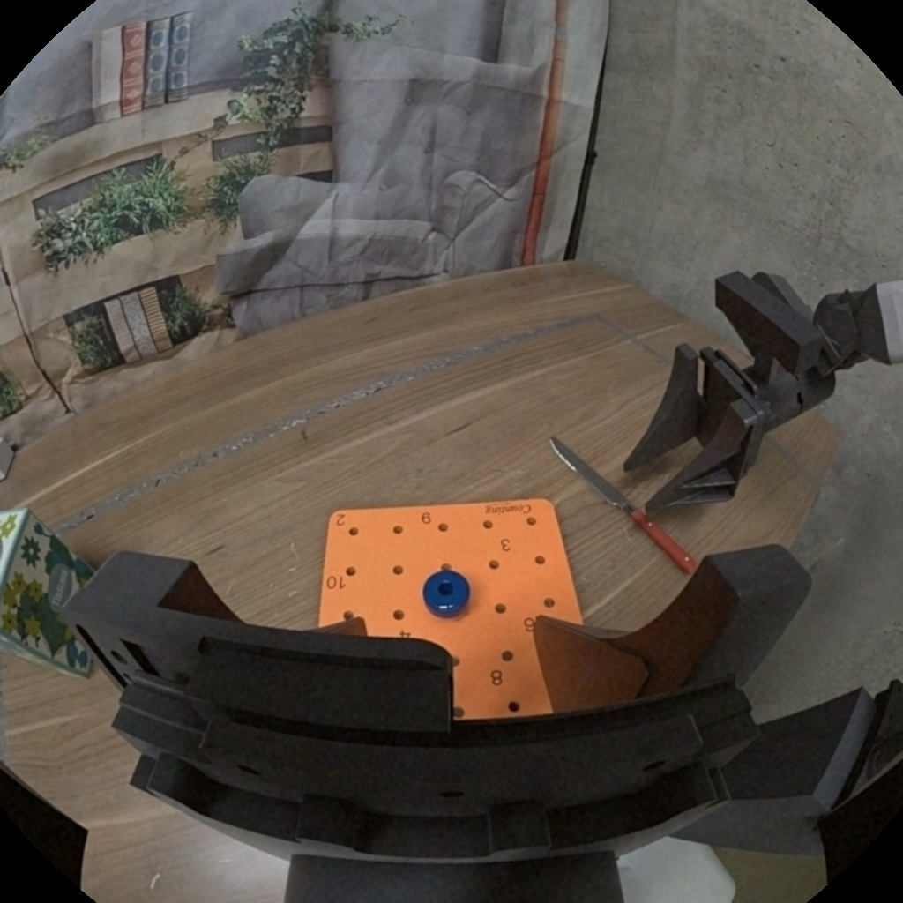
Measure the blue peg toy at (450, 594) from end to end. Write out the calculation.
Actual span ≈ 3.3 cm
Opposite edges: (422, 594), (470, 594)
Apparent span = 470 - 422 = 48 px
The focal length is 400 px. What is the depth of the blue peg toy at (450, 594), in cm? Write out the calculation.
Depth = focal length · actual span / apparent span = 400 · 3.3 / 48 = 27.5 cm
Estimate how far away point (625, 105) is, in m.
0.552
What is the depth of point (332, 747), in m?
0.027
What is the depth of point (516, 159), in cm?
62.7
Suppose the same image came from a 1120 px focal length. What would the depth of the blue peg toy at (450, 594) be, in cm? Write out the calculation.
Depth = focal length · actual span / apparent span = 1120 · 3.3 / 48 = 77.0 cm
